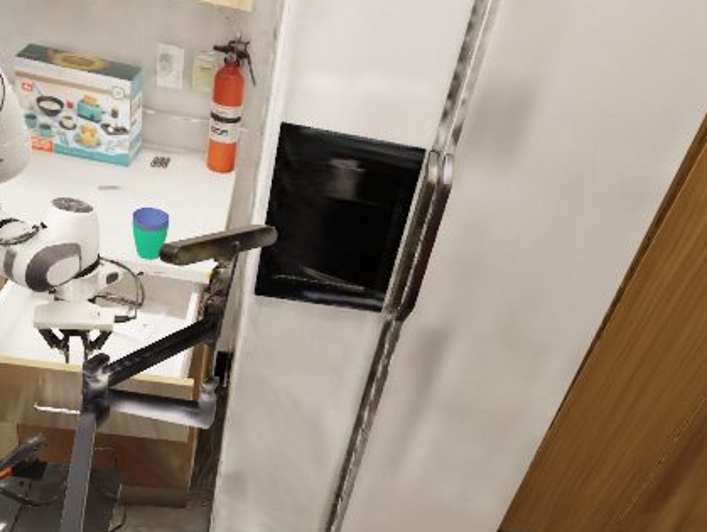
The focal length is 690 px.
What's the depth to the tall cupboard door seen at column 706, row 485 (cm)?
208
How far is the red fire extinguisher seen at column 228, row 83 beyond the refrigerator door seen at column 299, row 416 as seen from the camera (cm)?
28
Which has the larger distance to the camera, the toy kitchen set box seen at column 90, row 117 or the spot at column 98, row 311?
toy kitchen set box seen at column 90, row 117
Can you tell how far the spot at column 179, row 103 is from the camera (cm)?
201
Which lies at the greater depth: the spot at column 157, row 98 or the spot at column 501, row 254?
spot at column 157, row 98
Please report the distance between the lens and the spot at column 307, row 124. In cm, please.
123
What is the distance between the camera and the spot at column 37, row 230 (cm)?
113
